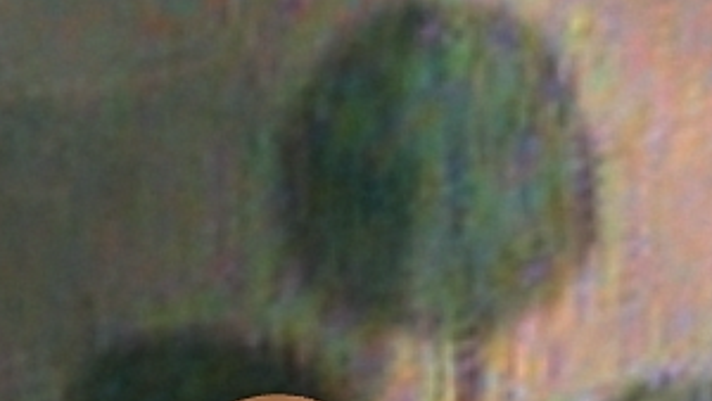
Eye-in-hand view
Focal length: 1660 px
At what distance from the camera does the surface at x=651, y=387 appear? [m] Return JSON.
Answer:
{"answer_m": 0.169}
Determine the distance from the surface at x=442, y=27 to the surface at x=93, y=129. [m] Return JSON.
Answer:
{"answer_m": 0.035}
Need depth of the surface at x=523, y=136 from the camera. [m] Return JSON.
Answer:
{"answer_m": 0.163}
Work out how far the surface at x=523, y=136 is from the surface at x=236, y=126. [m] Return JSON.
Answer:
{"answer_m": 0.028}
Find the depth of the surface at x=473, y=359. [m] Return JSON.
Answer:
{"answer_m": 0.167}
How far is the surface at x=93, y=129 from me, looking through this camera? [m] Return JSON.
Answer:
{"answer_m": 0.160}
